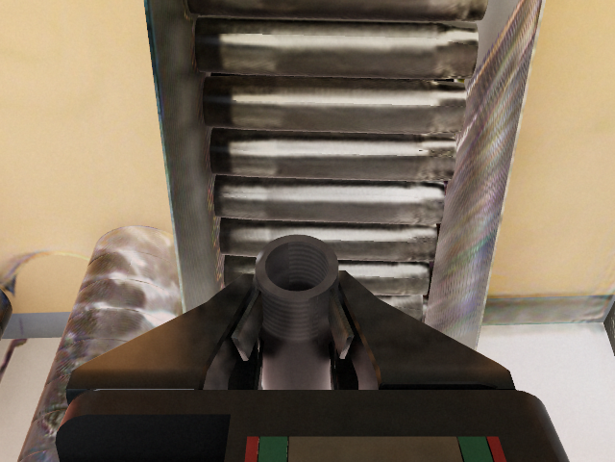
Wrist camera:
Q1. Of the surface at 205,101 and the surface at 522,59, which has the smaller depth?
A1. The surface at 522,59

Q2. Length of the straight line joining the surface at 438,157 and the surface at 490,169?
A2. 28 millimeters

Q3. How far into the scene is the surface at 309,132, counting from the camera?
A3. 265 millimeters

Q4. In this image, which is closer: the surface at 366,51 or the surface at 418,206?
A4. The surface at 366,51

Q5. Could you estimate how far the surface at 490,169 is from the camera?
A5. 238 millimeters

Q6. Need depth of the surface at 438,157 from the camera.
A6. 261 millimeters

